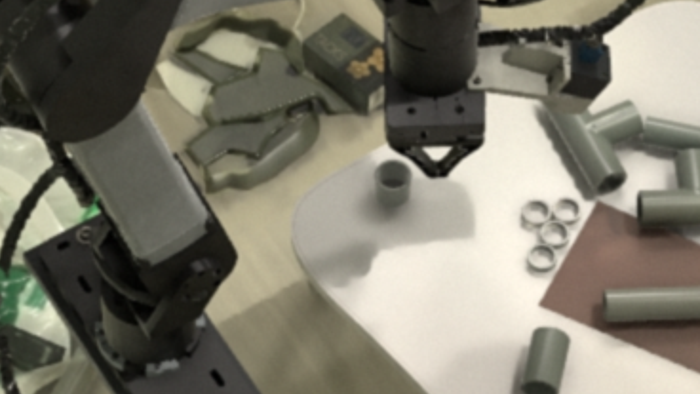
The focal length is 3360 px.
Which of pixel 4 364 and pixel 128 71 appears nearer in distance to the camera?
pixel 128 71

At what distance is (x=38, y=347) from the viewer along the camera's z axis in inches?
99.45

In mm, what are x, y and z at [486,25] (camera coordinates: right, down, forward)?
(88, -111, 2190)

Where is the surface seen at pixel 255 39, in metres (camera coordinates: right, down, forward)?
(-0.076, -0.127, 2.706)

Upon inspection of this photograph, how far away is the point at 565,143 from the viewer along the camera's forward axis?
92.91 inches

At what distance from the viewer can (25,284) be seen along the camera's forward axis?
2.564m

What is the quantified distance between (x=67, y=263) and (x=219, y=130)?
37.5 cm

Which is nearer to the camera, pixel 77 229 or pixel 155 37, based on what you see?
pixel 155 37

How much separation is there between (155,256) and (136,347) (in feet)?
0.378

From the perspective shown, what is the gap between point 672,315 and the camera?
7.478 feet

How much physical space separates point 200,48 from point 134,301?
53.6 cm

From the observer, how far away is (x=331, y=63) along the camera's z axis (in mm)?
2664

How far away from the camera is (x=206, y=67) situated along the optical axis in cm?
268.1

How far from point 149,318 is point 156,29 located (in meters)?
0.329

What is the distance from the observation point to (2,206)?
259.1cm

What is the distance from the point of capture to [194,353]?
89.03 inches
